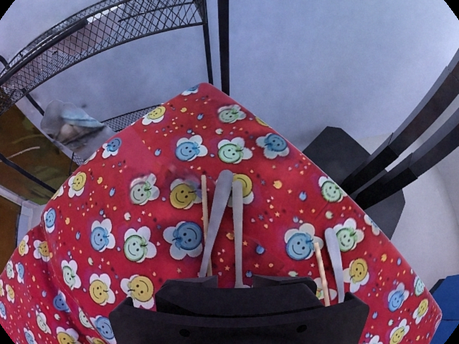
Prompt: Are the gripper and pixel (x=209, y=247) aligned to within 1.9 cm? Write 1 for yes and 0 for no.
Response: 0

Prompt: Are the gripper and the grey utensil near (x=331, y=244) aligned to within 5 cm? Write 1 for yes and 0 for no.
Response: 0

Prompt: How far left or right of the fingertips is pixel (x=203, y=180)?
Response: Close to 3.3 cm left.

Prompt: Left or right of the gripper: pixel (x=104, y=49)?
Response: Left, I think.

